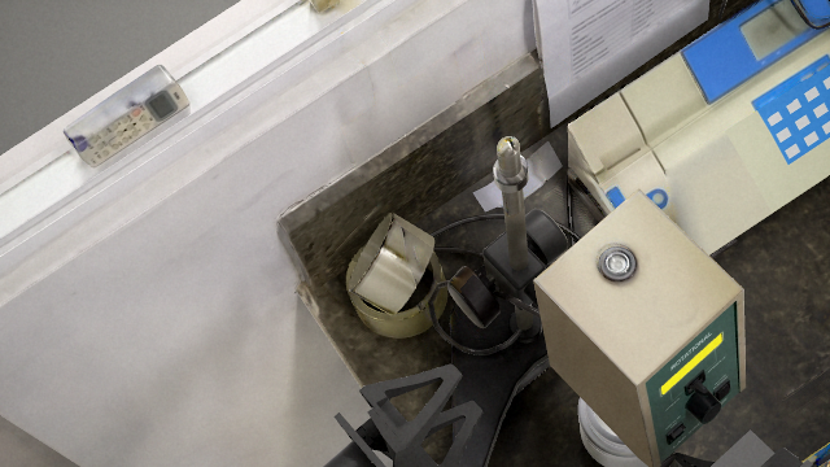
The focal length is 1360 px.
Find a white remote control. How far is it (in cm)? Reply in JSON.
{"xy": [99, 136], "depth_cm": 104.9}
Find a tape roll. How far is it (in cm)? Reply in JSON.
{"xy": [403, 254], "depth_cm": 126.6}
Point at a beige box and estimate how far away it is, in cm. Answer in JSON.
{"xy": [612, 309], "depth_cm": 93.9}
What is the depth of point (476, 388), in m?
1.289
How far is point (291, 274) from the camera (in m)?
1.364
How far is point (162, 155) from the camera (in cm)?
109.3
